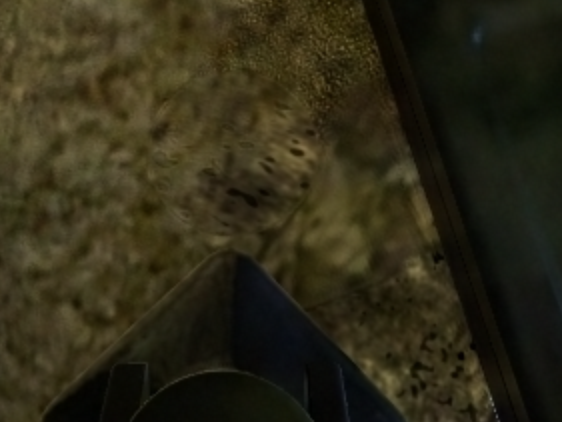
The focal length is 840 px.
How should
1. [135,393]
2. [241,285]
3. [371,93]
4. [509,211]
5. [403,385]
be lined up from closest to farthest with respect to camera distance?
[135,393] < [241,285] < [509,211] < [403,385] < [371,93]

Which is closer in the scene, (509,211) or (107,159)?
(509,211)

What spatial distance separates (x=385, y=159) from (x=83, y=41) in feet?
0.611

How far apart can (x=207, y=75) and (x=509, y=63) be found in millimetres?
165

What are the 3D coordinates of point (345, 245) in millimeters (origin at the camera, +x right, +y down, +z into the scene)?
(35, 18, 462)

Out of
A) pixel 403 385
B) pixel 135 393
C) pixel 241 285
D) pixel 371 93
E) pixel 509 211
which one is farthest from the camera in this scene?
pixel 371 93

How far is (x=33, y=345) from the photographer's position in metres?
0.445

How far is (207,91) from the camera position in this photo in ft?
1.561

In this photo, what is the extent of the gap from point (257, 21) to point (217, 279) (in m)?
0.305

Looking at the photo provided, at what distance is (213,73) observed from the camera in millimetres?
478

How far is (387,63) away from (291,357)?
31.0cm

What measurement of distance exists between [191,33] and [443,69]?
0.148 metres

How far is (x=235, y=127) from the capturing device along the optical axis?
47.2 cm

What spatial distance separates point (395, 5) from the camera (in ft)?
1.433

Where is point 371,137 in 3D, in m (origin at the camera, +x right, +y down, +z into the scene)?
(0.050, -0.042, 0.474)

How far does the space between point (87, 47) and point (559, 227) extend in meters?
0.275

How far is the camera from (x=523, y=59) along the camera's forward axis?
440 millimetres

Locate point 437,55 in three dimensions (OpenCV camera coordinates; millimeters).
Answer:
(79, -80, 429)

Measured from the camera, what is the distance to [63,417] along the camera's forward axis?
0.662 ft

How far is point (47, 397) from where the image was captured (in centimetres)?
44.0

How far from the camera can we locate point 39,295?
1.476ft

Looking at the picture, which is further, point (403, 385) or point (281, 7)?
point (281, 7)
